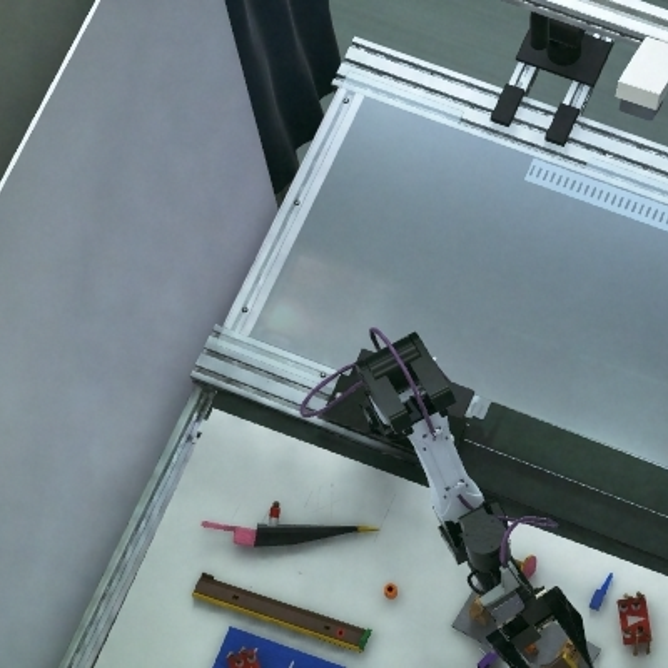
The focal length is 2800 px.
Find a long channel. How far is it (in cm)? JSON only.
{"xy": [348, 640], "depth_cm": 395.2}
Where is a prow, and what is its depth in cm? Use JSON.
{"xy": [301, 531], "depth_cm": 400.0}
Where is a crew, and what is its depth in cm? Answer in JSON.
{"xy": [637, 607], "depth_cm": 392.6}
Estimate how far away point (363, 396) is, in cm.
408.2
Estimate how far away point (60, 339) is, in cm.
352.7
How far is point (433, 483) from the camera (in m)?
3.719
